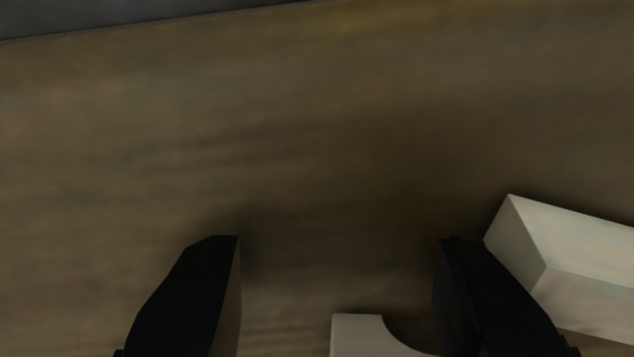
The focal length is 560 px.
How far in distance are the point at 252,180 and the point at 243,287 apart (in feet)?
0.116

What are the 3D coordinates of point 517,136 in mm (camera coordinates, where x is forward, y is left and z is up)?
(134, -48, 10)

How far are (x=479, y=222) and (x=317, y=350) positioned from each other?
6.3cm

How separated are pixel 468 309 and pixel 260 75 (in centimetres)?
6.8

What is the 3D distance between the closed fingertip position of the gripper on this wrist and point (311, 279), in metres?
0.012

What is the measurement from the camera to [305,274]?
0.156 metres

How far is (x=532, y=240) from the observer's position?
124 millimetres

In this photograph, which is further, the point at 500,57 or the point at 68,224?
the point at 68,224

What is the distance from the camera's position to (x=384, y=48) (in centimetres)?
12.4

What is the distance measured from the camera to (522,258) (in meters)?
0.126

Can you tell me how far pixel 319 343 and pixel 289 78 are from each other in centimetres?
8.4

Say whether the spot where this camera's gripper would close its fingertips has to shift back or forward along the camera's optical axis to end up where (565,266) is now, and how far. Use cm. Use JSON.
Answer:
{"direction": "back", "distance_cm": 3.0}

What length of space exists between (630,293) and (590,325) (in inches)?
0.43

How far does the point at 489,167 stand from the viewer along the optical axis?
13.9 centimetres

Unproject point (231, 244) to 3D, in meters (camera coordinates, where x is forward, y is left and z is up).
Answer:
(0.138, 0.021, -0.016)

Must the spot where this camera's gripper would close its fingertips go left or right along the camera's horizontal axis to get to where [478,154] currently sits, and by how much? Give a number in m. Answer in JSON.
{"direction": "right", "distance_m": 0.034}

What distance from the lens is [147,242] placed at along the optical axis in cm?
15.1

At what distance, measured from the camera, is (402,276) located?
0.511ft

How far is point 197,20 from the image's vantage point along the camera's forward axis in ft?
0.398

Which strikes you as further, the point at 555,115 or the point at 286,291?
the point at 286,291

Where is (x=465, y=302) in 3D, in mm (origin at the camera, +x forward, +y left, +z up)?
(117, -31, -26)

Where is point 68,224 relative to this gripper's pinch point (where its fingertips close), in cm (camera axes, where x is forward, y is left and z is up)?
(0.1, 7.1, 1.2)

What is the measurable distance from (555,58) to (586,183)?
35 mm

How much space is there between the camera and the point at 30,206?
0.146 meters

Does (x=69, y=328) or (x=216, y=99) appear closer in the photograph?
(x=216, y=99)
